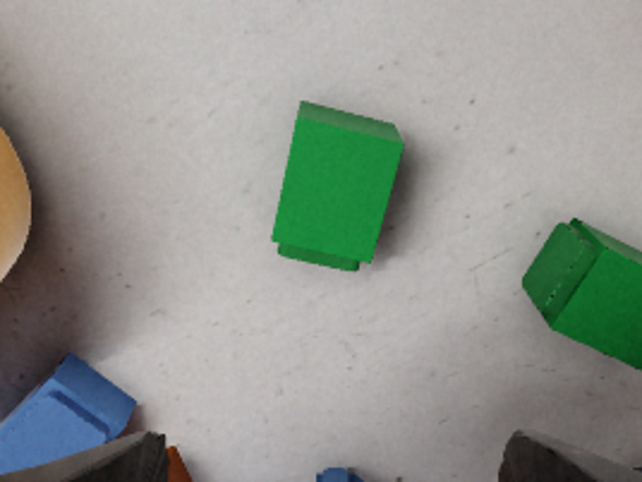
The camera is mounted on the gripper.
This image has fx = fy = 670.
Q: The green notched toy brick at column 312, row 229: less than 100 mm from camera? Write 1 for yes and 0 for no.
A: 0
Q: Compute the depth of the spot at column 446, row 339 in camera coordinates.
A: Approximately 252 mm.
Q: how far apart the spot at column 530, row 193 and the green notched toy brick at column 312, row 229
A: 81 mm
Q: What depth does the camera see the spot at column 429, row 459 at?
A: It's 271 mm away.
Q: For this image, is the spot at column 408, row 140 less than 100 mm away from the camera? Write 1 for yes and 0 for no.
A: 0
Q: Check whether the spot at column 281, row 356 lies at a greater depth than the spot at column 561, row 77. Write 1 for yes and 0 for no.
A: 1
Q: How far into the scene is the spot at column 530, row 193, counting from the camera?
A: 233 mm, roughly.
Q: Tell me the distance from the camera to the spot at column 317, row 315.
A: Roughly 249 mm from the viewpoint.
